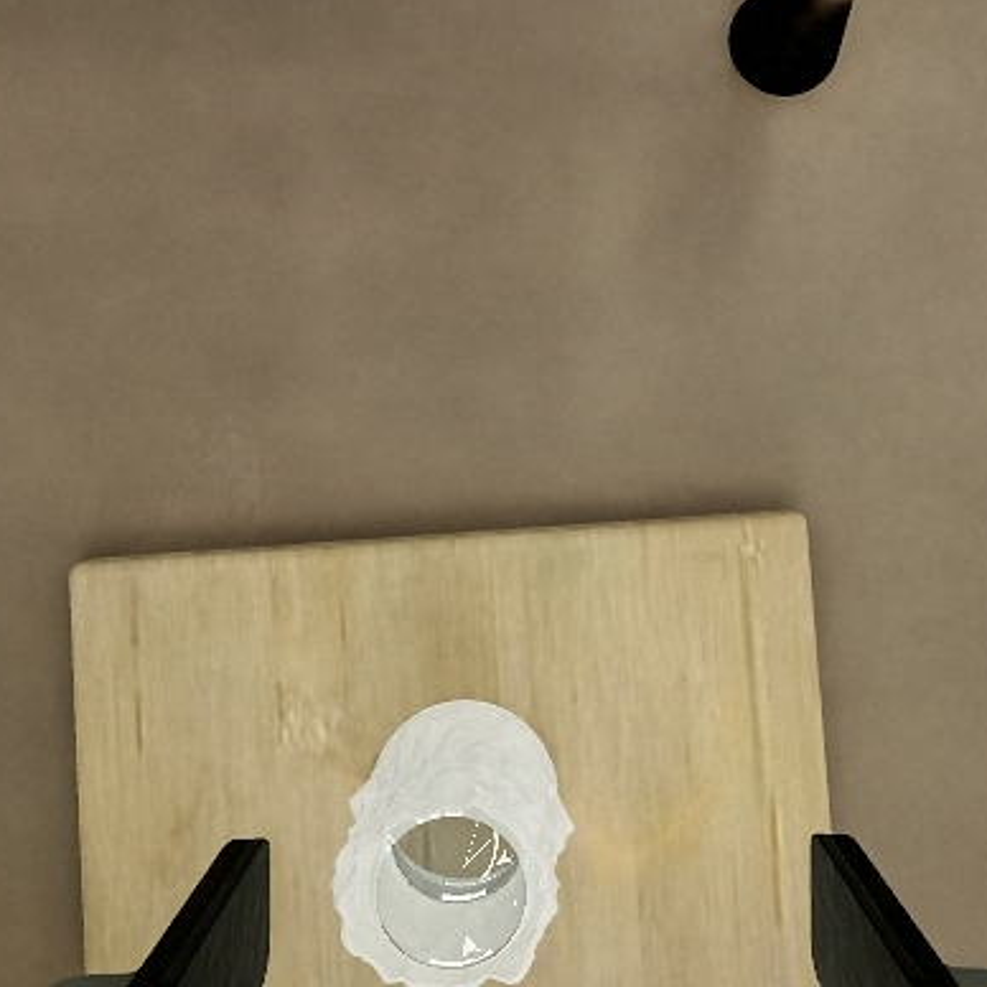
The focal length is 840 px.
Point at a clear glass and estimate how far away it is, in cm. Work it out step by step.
Pixel: (423, 845)
Edge pixels: (353, 825), (554, 868)
Span in pixels = sqrt((554 - 353)^2 + (868 - 825)^2) = 206 px
True span ≈ 5.5 cm
Depth = focal length * true span / span in pixels = 840 * 5.5 / 206 = 22.4 cm
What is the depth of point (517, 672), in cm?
26.9
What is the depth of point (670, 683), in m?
0.270
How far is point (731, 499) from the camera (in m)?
0.288
